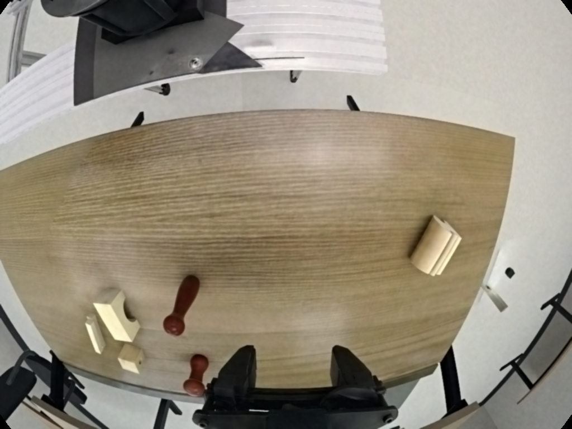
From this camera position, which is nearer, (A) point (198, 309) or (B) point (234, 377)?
(B) point (234, 377)

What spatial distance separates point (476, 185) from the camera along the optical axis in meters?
0.21

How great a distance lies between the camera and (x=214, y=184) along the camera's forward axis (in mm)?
193

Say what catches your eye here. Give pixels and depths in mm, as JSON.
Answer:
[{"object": "grooved wooden block", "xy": [434, 230], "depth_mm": 202}, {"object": "thin wooden strip", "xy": [93, 331], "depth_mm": 225}, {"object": "red wooden peg", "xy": [197, 375], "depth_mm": 236}]

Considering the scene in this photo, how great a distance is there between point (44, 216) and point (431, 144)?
434 mm

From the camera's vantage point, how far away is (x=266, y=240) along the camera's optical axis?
0.21 meters

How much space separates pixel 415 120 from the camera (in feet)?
0.60

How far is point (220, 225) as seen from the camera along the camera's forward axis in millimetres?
206

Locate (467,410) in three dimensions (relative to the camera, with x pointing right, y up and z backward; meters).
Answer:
(0.283, -0.306, -0.207)

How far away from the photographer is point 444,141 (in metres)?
0.19

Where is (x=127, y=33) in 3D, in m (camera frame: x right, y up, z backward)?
(-0.124, 0.140, -0.120)

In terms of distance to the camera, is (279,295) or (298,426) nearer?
(298,426)

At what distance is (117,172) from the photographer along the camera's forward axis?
18.1 centimetres

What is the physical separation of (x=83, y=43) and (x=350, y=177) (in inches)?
11.65

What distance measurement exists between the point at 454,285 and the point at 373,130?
239 millimetres

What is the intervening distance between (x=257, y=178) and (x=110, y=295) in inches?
8.45

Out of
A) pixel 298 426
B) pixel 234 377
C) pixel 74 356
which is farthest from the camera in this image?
pixel 74 356

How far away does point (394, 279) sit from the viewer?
0.793 ft
